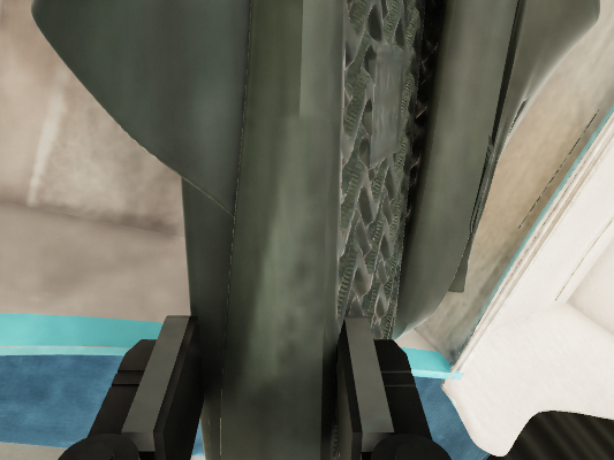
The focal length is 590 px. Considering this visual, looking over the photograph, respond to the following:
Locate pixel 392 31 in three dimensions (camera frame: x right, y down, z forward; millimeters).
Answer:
(19, -45, 134)

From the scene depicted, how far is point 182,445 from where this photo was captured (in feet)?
0.357

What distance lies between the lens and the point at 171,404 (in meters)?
0.099

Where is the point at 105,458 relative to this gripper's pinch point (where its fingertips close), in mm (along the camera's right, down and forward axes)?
(-21, 3, -41)

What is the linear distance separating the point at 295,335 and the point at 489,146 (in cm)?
10.3

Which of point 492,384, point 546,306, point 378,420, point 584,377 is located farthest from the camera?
point 546,306

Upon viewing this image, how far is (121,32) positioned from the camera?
10.2 centimetres

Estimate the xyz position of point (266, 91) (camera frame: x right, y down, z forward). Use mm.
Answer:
(-7, -23, 100)

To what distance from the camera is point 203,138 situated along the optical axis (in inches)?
4.24

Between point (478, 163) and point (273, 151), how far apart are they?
102mm

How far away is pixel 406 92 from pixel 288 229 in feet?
0.267

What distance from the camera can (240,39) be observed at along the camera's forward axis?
0.329 ft

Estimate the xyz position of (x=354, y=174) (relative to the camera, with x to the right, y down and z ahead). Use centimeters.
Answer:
(0.9, -1.1, 12.0)

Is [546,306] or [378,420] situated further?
[546,306]

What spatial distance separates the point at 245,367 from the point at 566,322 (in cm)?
31.9

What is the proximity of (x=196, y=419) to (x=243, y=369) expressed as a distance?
0.048ft

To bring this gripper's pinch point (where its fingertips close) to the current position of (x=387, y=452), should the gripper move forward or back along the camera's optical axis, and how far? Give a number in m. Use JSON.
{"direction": "back", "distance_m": 0.037}

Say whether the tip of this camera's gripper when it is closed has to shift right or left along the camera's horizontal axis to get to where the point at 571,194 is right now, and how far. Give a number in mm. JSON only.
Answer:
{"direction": "right", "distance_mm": 105}

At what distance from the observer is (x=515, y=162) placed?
0.804 feet

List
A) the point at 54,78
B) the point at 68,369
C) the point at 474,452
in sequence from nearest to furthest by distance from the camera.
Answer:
the point at 54,78 → the point at 68,369 → the point at 474,452

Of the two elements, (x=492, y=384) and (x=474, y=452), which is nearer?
(x=492, y=384)

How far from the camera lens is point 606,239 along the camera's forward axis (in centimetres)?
38.3

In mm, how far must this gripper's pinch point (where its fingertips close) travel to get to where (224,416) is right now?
15

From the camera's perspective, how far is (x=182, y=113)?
0.347 ft

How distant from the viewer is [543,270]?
0.310 meters

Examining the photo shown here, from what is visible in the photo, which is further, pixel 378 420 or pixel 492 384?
pixel 492 384

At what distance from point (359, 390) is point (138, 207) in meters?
0.195
